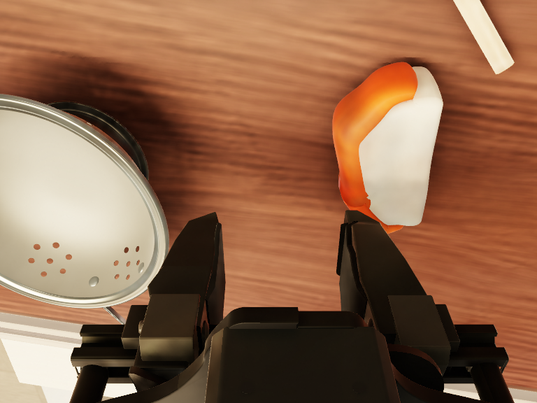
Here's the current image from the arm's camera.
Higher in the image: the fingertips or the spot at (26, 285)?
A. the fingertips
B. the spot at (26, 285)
A
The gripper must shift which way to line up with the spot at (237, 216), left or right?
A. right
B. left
B
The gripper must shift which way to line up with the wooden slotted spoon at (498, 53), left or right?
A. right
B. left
A
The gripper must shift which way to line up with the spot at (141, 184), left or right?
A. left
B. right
A
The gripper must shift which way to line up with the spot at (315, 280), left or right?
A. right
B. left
A
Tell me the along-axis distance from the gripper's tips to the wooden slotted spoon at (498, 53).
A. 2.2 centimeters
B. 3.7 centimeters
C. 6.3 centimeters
B
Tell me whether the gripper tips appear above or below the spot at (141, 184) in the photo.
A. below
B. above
A
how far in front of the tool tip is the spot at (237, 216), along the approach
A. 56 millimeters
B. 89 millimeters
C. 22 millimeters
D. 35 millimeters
A
